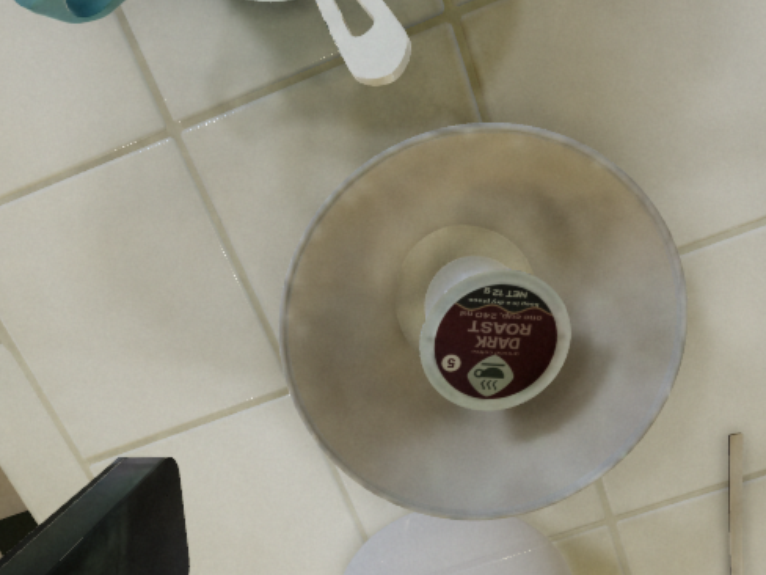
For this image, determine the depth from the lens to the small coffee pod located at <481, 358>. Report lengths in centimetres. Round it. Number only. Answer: 18
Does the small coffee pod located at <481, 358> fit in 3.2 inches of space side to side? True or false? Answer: true
